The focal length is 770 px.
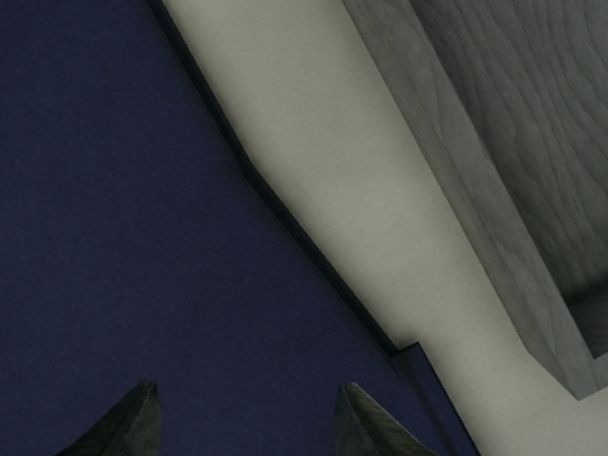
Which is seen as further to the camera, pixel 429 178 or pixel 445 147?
pixel 429 178

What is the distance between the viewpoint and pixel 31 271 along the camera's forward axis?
212mm

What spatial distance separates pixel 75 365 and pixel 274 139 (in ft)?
0.280

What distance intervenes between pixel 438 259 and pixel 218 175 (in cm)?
6.8

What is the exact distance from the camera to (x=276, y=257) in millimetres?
214

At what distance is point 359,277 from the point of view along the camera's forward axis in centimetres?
22.6

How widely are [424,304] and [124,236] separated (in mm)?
88

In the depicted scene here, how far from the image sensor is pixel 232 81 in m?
0.216

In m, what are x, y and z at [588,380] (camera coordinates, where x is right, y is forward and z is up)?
(0.069, 0.191, -0.037)

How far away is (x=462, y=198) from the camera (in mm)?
196

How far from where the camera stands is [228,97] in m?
0.216

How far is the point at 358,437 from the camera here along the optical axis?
124 millimetres

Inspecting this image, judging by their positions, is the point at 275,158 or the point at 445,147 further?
the point at 275,158

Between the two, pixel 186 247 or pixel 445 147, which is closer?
pixel 445 147

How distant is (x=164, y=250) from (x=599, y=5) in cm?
13.5

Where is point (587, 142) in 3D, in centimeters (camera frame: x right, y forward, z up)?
(7.8, 21.8, 2.4)

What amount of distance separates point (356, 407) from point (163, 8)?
12.9 centimetres

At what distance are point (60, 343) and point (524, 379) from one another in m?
0.136

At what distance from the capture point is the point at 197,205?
21.1 cm

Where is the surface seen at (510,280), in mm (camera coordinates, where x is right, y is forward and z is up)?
(51, 192, -13)

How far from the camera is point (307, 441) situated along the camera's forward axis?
0.732ft
